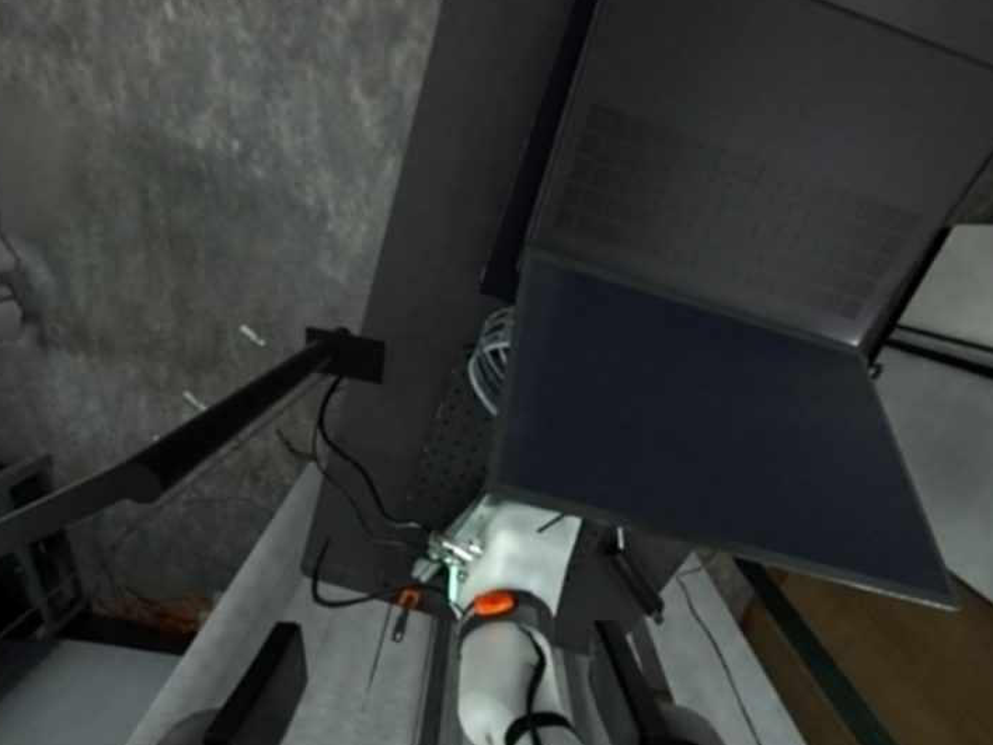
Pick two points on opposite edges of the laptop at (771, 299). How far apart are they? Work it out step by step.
Physical span ~ 40.7 cm
Edges: (710, 549), (844, 7)
Span in pixels = sqrt((844 - 710)**2 + (549 - 7)**2) = 558 px
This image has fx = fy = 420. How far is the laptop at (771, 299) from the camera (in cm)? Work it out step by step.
Distance from the camera = focal length * physical span / span in pixels = 420 * 40.7 / 558 = 30.6 cm
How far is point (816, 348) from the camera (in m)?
0.393
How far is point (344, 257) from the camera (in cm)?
143.8
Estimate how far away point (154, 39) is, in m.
1.216
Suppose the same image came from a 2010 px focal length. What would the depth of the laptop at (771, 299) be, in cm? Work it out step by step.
Distance from the camera = focal length * physical span / span in pixels = 2010 * 40.7 / 558 = 146.6 cm
